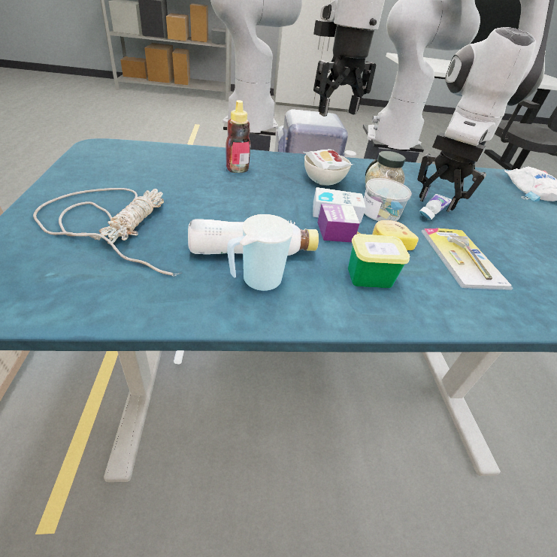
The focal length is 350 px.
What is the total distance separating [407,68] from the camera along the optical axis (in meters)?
1.024

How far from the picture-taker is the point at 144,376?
3.653ft

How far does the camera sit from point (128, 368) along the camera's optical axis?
1.042 meters

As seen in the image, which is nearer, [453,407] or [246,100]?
[246,100]

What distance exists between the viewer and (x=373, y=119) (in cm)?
120.6

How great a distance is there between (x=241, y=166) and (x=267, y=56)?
1.285ft

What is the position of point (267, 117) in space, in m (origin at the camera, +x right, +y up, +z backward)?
(-0.034, 0.523, -1.120)

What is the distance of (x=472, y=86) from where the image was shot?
65.5 centimetres

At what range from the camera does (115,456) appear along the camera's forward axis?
997mm

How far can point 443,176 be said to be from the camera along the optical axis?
0.783 m

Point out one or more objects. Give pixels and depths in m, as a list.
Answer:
- green tub (369, 274): 0.575 m
- razor pack (468, 272): 0.654 m
- toothpaste tube (439, 201): 0.806 m

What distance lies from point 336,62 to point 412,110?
1.627ft

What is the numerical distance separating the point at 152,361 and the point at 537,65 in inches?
52.24

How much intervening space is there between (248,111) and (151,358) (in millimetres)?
908

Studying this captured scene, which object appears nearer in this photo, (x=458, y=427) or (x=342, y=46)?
(x=342, y=46)

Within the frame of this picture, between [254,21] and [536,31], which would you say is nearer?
[536,31]

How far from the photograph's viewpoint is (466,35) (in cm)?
96.1

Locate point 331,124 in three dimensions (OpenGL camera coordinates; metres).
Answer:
(0.183, 0.530, -1.184)
